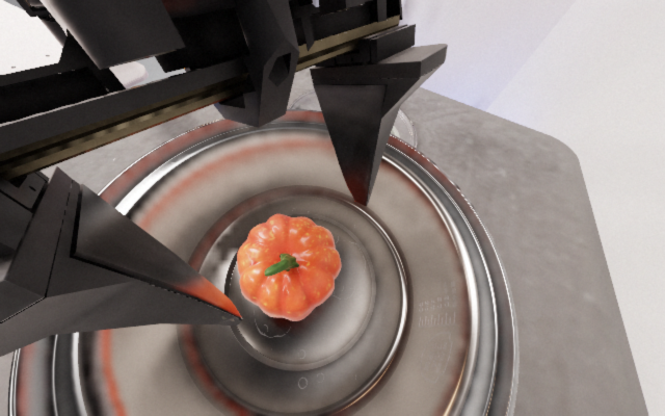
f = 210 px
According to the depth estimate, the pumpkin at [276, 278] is 138 mm from the camera.
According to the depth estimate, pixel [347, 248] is 212 mm from the camera.
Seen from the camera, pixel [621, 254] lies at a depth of 291 mm.
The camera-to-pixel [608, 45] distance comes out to 482 mm.
